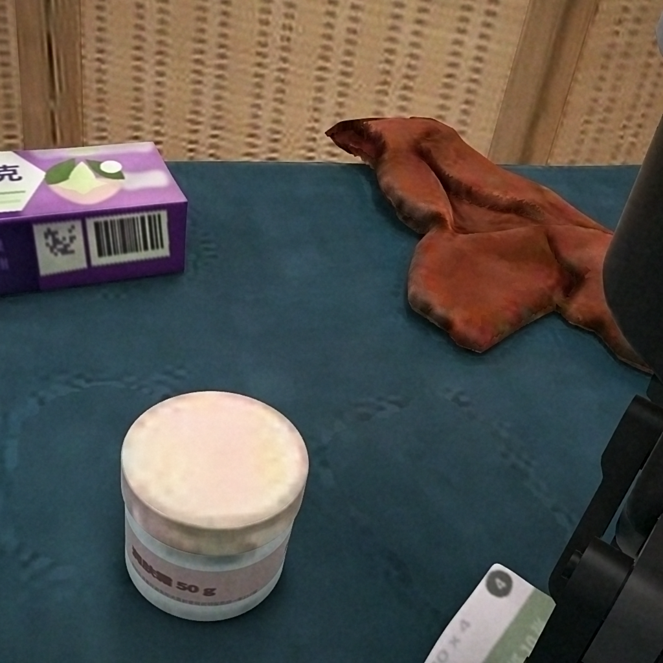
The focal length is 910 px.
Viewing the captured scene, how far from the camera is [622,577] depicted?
0.463 ft

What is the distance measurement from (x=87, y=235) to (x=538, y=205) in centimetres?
23.1

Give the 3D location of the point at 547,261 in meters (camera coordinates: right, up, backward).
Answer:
(0.105, 0.034, -0.440)

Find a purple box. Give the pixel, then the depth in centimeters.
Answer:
(50, 236), 37.9 centimeters

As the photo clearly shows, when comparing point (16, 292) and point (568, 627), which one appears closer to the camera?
point (568, 627)

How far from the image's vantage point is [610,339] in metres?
0.419

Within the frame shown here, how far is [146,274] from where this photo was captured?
0.412 m

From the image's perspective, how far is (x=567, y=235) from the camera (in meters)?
0.455

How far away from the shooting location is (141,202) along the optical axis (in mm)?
389

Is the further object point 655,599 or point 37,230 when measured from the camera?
point 37,230

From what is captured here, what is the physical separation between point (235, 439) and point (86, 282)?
159mm

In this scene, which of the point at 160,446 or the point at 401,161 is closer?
the point at 160,446

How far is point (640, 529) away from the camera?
0.164 meters

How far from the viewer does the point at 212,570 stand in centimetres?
26.1

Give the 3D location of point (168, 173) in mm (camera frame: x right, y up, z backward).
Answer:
(-74, 72, -412)

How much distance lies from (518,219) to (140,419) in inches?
10.47

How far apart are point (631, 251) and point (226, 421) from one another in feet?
0.498

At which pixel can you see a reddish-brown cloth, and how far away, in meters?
(522, 250), 0.437 meters

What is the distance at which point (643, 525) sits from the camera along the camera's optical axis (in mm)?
163
